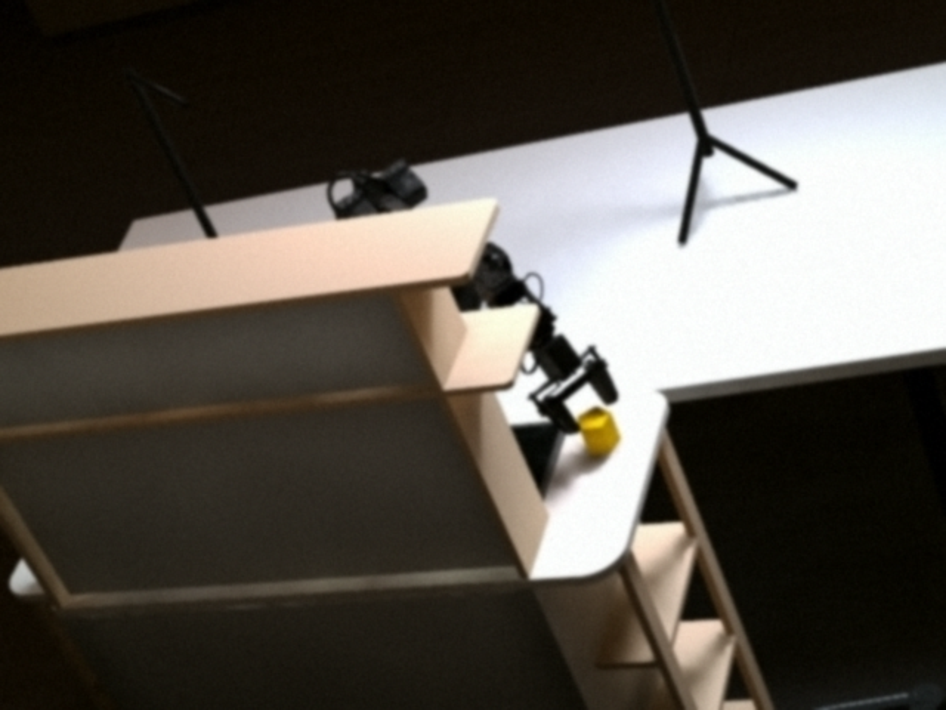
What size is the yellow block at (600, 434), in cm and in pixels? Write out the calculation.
Real size ~ 5.3 cm
Edges: (590, 409), (608, 454)
Size in pixels = sqrt((608 - 590)**2 + (454 - 409)**2) = 48 px
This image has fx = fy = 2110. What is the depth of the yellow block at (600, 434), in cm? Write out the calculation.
Depth = focal length * real size / size in pixels = 2110 * 5.3 / 48 = 233.0 cm
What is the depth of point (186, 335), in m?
2.157
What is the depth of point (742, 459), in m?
3.150
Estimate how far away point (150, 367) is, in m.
2.203
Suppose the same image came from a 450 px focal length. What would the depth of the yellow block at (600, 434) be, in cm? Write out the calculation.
Depth = focal length * real size / size in pixels = 450 * 5.3 / 48 = 49.7 cm
